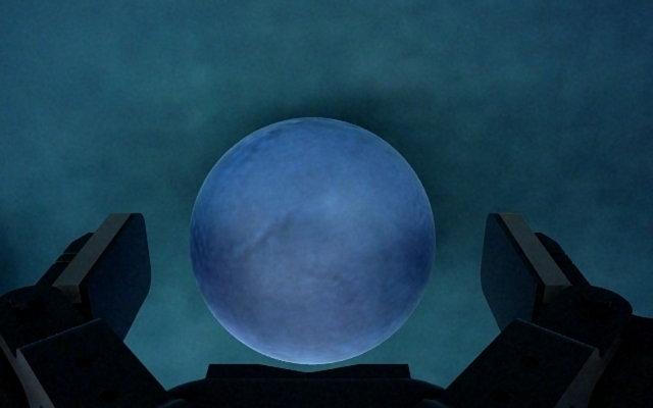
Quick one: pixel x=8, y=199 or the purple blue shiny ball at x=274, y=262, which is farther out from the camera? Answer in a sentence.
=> Looking at the purple blue shiny ball at x=274, y=262 and pixel x=8, y=199, the one further back is pixel x=8, y=199.
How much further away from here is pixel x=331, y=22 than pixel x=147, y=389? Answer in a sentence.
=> Pixel x=331, y=22 is more remote from the camera than pixel x=147, y=389 by 8.5 cm.
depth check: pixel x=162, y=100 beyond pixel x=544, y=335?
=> Yes.
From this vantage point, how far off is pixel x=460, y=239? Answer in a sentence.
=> Seen from the camera, pixel x=460, y=239 lies at a depth of 18.9 cm.
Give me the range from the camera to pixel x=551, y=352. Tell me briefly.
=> The photo places pixel x=551, y=352 at a depth of 8.4 cm.
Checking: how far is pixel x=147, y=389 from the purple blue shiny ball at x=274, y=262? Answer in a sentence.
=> As the crow flies, pixel x=147, y=389 to the purple blue shiny ball at x=274, y=262 is 5.0 cm.
